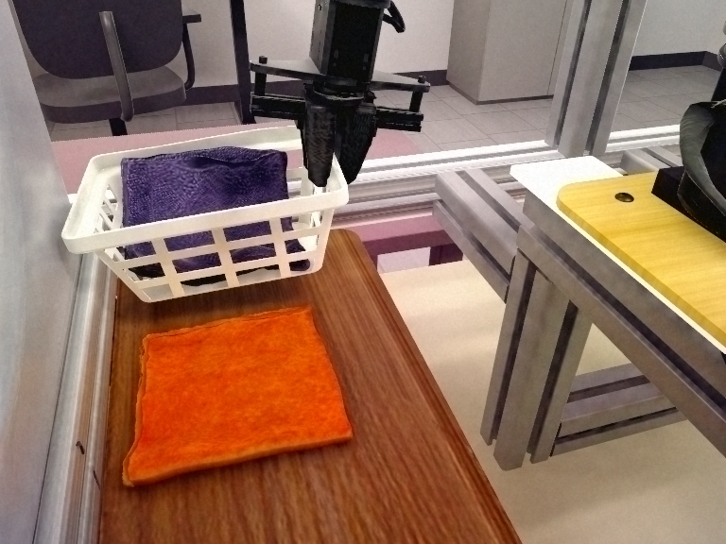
Q1. Compute the norm of the vector from the folded cloth at <291, 389> to the spot at pixel <343, 101>. Measure in centimetres.
A1. Approx. 15.4 centimetres.

Q2. Now find how far the spot at pixel <711, 400> is from the white basket at <93, 192>. Measure in centimetres.
A2. Approx. 33.1 centimetres.

Q3. what's the real distance the spot at pixel <42, 420> to the spot at pixel <552, 286>
Measure in centimetres.
A3. Approx. 25.6 centimetres.

Q4. Distance between the spot at pixel <222, 354> and the spot at pixel <394, 370> please
Measure in centimetres.
A4. Approx. 9.6 centimetres.

Q5. Give me the range from the camera to the folded cloth at <291, 389>. Measure in centimetres.
A5. Approx. 29.5 centimetres.

